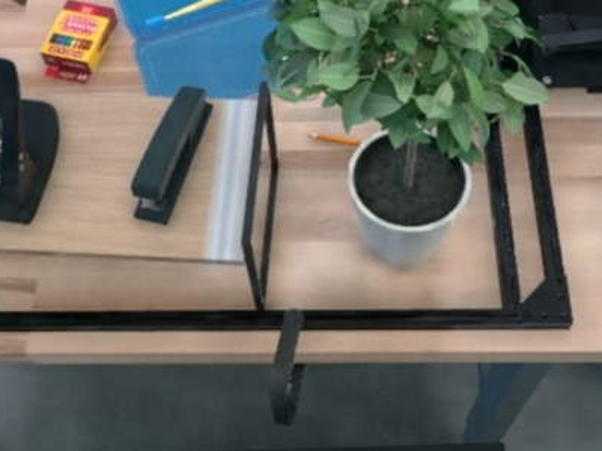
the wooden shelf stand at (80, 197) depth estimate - 92.9 cm
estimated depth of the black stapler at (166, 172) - 87.8 cm
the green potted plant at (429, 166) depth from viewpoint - 96.6 cm
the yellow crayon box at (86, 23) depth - 119.3 cm
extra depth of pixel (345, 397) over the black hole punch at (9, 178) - 93.8 cm
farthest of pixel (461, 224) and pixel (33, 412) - Pixel (33, 412)
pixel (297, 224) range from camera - 107.1 cm
